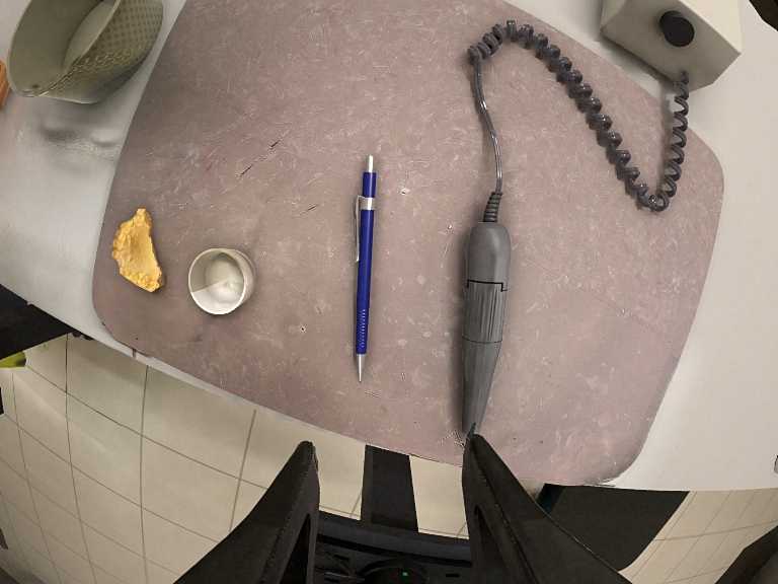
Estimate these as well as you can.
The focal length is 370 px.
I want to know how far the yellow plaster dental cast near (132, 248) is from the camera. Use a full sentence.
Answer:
In camera coordinates, the yellow plaster dental cast near (132, 248) has a depth of 24.3 cm.
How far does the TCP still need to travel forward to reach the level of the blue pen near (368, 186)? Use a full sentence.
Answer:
For the fingertips to be even with the blue pen near (368, 186), the arm must advance 18.2 cm.
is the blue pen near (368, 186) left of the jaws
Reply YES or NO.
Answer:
YES
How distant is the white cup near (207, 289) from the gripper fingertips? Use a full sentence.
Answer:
The white cup near (207, 289) sits 21.3 cm from the gripper's fingertips.
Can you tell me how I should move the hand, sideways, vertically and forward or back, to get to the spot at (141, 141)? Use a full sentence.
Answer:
My fingers reach the spot at (141, 141) once I move 20.0 cm to the left, 7.7 cm up and 20.6 cm forward.
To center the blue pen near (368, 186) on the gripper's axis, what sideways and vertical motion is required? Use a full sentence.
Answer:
The alignment correction needed for the blue pen near (368, 186) in the gripper frame is 1.3 cm to the left and 3.1 cm up.
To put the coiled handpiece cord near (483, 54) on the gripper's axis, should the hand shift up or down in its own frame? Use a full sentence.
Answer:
To aim directly at the coiled handpiece cord near (483, 54), the end effector must shift, in its own frame, up.
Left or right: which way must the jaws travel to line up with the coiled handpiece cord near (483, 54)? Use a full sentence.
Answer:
The coiled handpiece cord near (483, 54) lies to the gripper's right.
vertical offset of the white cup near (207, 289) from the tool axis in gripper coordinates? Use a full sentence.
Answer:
For the arm to point straight at the white cup near (207, 289), its up/down shift in the tool frame is 3.6 cm down.
